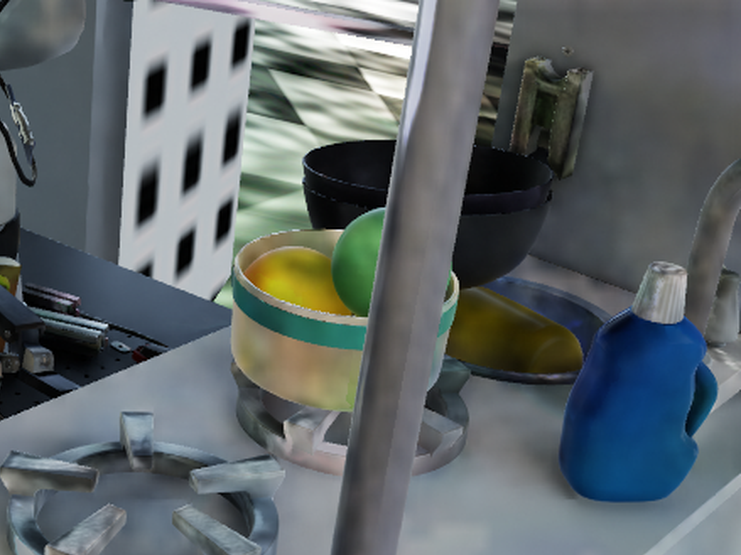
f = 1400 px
Query: The blue bottle at pixel <630, 447> — how wide is it in reality?
Result: ~6.9 centimetres.
Query: From end to end, how long is the blue bottle at pixel <630, 447>?
Result: ~10.1 centimetres.
Query: please estimate depth for the blue bottle at pixel <630, 447>
Result: ~71.6 centimetres.
